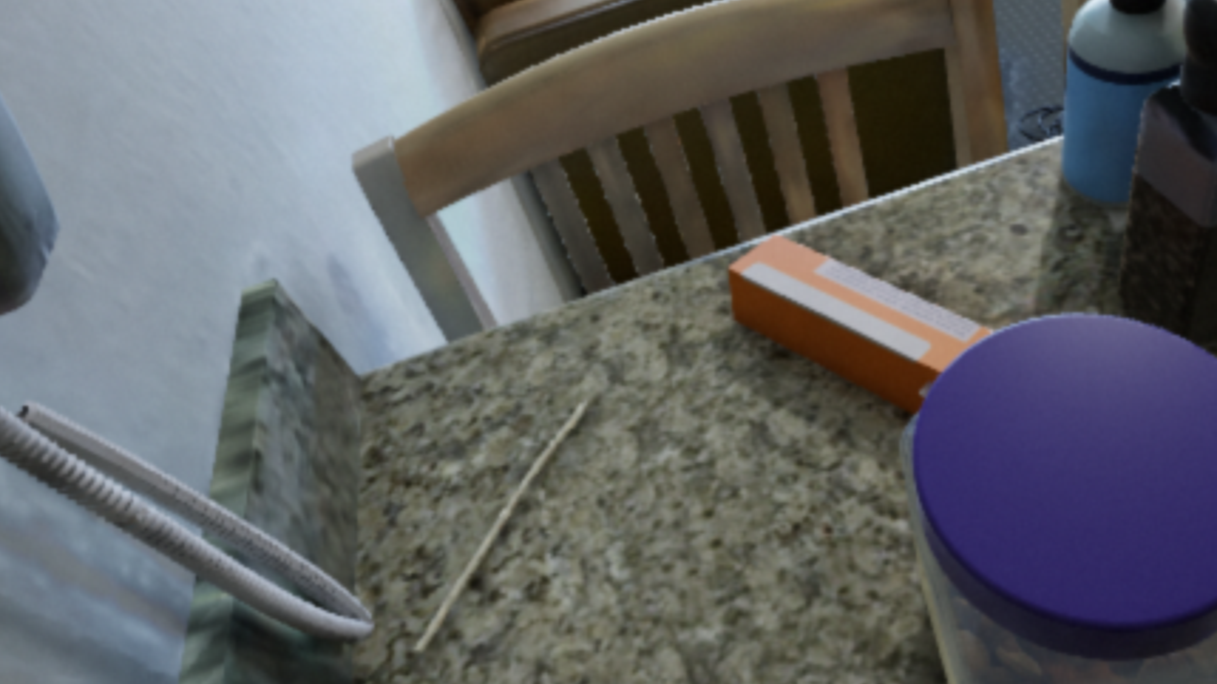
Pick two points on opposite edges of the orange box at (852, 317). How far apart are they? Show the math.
Actual size ≈ 5.8 cm
Edge pixels: (828, 371), (871, 278)
Size in pixels = √((871 − 828)² + (371 − 278)²) = 102 px
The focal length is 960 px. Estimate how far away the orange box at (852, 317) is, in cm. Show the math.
Depth = focal length × actual size ÷ size in pixels = 960 × 5.8 ÷ 102 = 54.6 cm
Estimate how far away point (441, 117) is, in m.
0.673
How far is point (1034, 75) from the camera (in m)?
2.163
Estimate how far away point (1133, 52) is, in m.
0.502
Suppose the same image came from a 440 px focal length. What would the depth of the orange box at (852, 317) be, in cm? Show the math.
Depth = focal length × actual size ÷ size in pixels = 440 × 5.8 ÷ 102 = 25.0 cm
